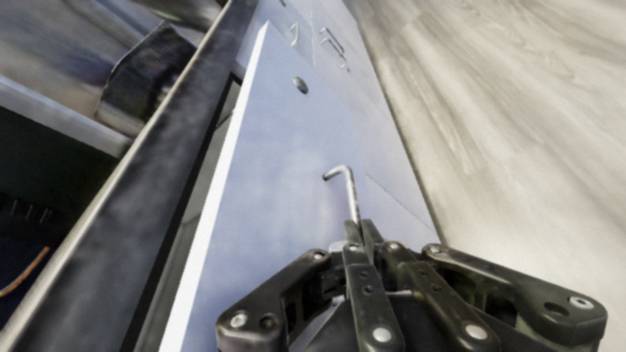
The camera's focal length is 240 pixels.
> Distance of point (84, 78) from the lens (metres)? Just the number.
0.269
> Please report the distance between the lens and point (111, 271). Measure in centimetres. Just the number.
12.5
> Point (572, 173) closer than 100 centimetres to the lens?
Yes.
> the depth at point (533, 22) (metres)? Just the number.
0.977
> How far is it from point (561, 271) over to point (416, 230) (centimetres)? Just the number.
37.8
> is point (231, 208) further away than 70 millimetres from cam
Yes.
